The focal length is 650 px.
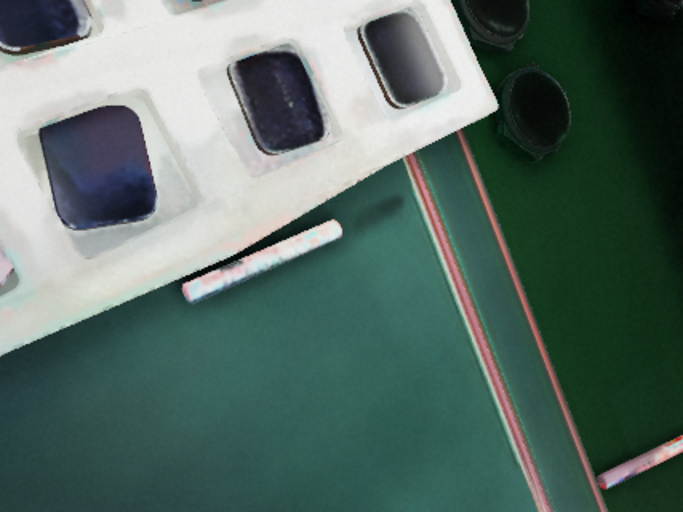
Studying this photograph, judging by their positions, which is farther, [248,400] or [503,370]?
[503,370]

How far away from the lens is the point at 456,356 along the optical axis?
0.357 metres

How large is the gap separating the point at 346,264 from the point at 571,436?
174 millimetres

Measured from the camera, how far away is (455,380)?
1.164 ft

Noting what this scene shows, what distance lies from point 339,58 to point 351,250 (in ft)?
0.314

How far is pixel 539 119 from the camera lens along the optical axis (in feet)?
1.307

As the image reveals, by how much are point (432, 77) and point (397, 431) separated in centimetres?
18.2

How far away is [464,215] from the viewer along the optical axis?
37.1cm

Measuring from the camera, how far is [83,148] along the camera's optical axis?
0.841 feet

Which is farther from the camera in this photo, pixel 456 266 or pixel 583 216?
pixel 583 216

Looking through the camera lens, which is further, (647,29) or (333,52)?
(647,29)

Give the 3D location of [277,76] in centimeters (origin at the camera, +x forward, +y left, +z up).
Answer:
(29.5, 2.9, 8.1)

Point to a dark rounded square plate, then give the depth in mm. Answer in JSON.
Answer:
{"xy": [98, 160], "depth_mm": 258}

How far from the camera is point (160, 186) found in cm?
27.2

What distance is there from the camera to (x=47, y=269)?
0.788 ft

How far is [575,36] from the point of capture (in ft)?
1.441

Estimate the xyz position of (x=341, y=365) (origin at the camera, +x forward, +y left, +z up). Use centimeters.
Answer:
(32.8, 0.0, -5.5)

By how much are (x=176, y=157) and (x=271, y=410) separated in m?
0.125
